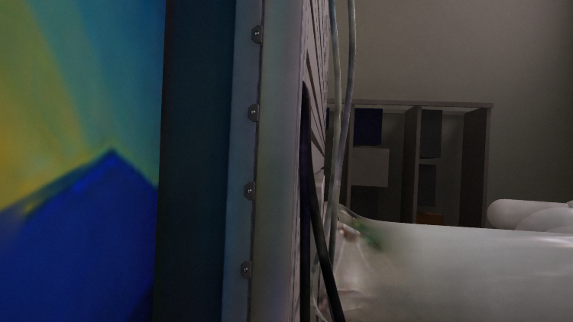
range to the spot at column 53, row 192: 13 cm
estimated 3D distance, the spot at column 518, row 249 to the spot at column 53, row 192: 43 cm
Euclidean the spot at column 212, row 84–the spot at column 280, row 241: 9 cm
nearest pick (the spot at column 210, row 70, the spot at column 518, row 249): The spot at column 210, row 70
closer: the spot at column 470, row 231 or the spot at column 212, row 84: The spot at column 212, row 84
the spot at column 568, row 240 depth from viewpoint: 42 cm
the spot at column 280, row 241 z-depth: 20 cm
